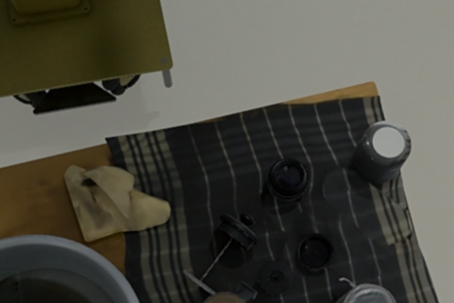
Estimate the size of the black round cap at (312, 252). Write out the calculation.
Physical size ~ 6.0 cm
Opposite edges: (296, 252), (334, 252)
Size in the image = 334 - 296 = 38 px
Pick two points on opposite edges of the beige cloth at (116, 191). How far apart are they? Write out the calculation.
Physical size ~ 10.5 cm
Opposite edges: (111, 166), (125, 231)
Size in the image = sqrt((125 - 111)**2 + (231 - 166)**2) = 66 px
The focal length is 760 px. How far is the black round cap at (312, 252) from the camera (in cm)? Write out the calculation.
Distance = focal length * physical size / size in the image = 760 * 6.0 / 38 = 120.0 cm
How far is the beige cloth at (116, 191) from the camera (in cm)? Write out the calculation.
Distance = focal length * physical size / size in the image = 760 * 10.5 / 66 = 120.9 cm
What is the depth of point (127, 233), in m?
1.20
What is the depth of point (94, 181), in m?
1.21
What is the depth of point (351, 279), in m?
1.23
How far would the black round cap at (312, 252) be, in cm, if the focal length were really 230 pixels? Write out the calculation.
Distance = focal length * physical size / size in the image = 230 * 6.0 / 38 = 36.3 cm
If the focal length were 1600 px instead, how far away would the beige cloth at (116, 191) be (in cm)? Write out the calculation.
Distance = focal length * physical size / size in the image = 1600 * 10.5 / 66 = 254.5 cm
